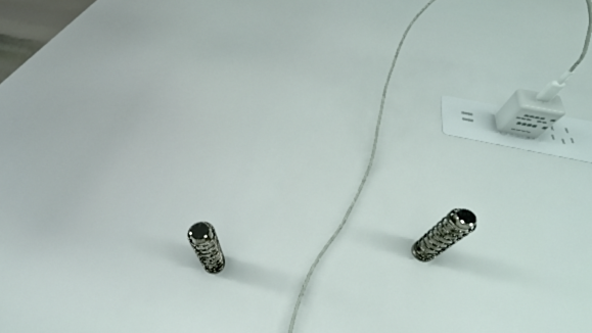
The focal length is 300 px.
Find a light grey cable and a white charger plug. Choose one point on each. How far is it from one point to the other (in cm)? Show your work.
Light grey cable: pixel (350, 208), depth ≈ 23.6 cm
White charger plug: pixel (524, 109), depth ≈ 25.6 cm
Gap across the image ≈ 17.8 cm
Depth gap = 25.6 - 23.6 = 2.0 cm
Distance = sqrt(gap across the image^2 + depth gap^2) = sqrt(17.8^2 + 2.0^2) = 17.9 cm
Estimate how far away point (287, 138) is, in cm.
28.0
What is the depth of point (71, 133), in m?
0.283
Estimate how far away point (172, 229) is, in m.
0.230
